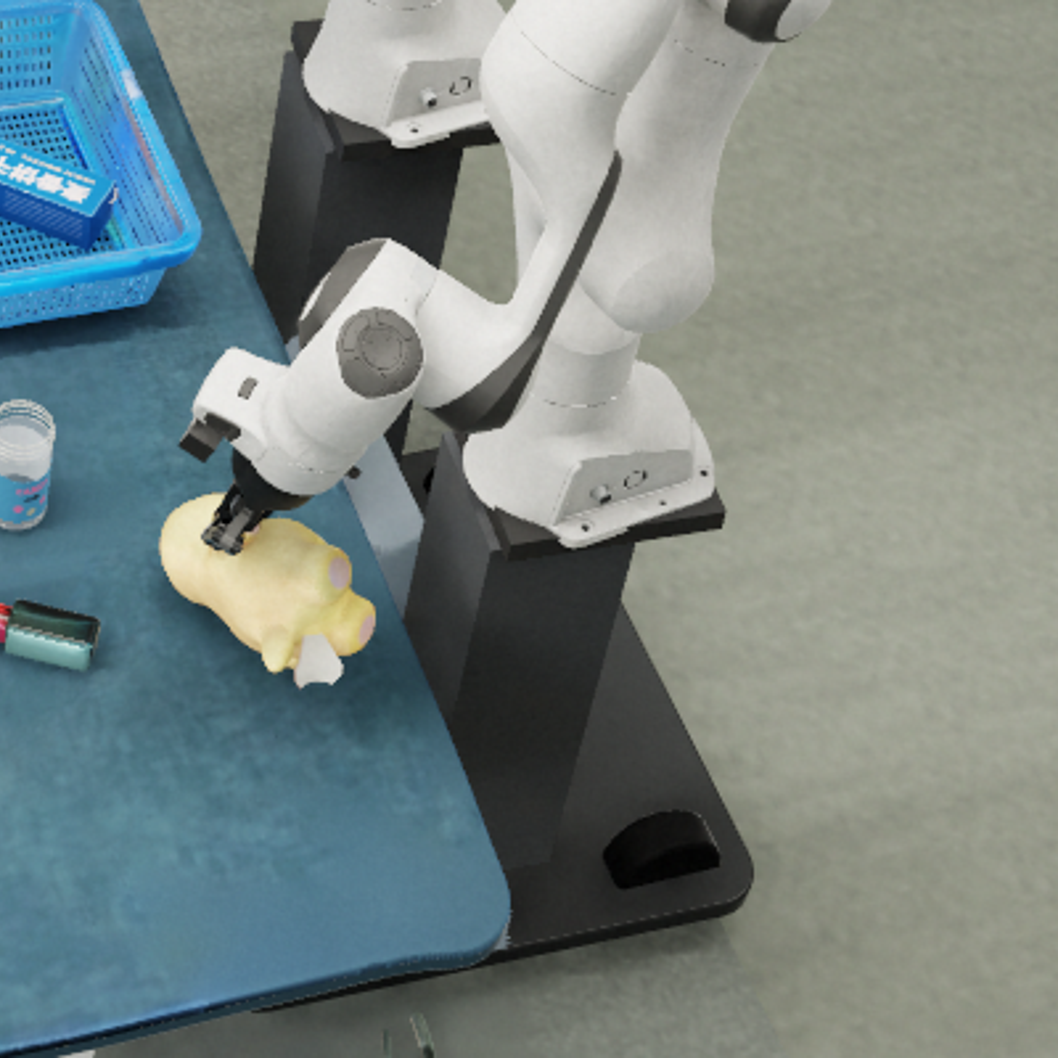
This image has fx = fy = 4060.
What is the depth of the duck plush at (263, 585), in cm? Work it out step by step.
Real span ~ 10.8 cm
Edges: (228, 626), (311, 531)
Apparent span = sqrt((311 - 228)**2 + (626 - 531)**2) = 126 px
Depth = focal length * real span / apparent span = 4060 * 10.8 / 126 = 348.0 cm
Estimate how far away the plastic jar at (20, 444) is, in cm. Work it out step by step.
Real span ~ 11.4 cm
Edges: (11, 528), (25, 399)
Apparent span = sqrt((25 - 11)**2 + (528 - 399)**2) = 130 px
Depth = focal length * real span / apparent span = 4060 * 11.4 / 130 = 356.0 cm
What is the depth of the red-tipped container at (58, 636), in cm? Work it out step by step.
Real span ~ 7.8 cm
Edges: (5, 624), (97, 646)
Apparent span = sqrt((97 - 5)**2 + (646 - 624)**2) = 95 px
Depth = focal length * real span / apparent span = 4060 * 7.8 / 95 = 333.3 cm
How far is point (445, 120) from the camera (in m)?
3.842
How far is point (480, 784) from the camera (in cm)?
381.0
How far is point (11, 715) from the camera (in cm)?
332.7
